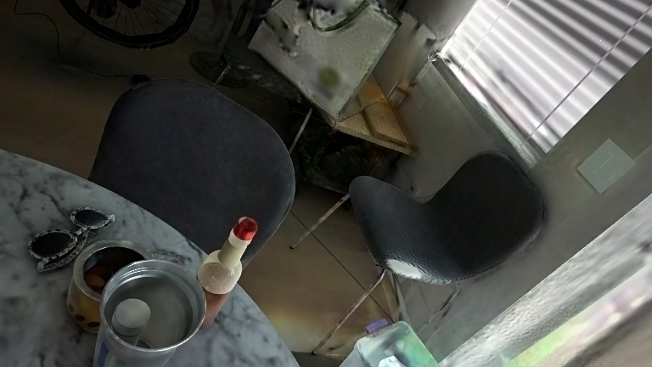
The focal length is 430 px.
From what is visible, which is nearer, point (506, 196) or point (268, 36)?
point (506, 196)

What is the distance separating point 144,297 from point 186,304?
5.1 centimetres

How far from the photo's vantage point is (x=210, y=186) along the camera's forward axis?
0.913 m

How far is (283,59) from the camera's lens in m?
1.777

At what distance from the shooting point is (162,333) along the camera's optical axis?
0.473 meters

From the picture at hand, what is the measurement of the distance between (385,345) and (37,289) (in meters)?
1.225

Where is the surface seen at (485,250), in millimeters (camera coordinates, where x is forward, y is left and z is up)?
(1406, -525, -220)

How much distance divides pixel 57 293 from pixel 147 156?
468mm

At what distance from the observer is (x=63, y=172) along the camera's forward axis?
607 mm

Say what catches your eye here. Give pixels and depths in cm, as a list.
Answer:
- sunglasses [45, 250]: 49.5 cm
- chair [485, 213]: 146.2 cm
- hot sauce bottle [218, 273]: 47.1 cm

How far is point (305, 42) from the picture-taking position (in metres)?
1.706

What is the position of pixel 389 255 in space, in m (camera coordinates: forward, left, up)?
(1.306, -0.194, -0.220)

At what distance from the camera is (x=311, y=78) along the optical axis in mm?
1767

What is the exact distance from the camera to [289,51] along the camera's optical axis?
1746 mm

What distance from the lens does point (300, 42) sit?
171.0 cm

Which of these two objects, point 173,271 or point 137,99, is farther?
point 137,99

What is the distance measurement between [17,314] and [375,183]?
4.131ft

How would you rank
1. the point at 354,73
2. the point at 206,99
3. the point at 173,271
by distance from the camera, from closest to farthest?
the point at 173,271 < the point at 206,99 < the point at 354,73
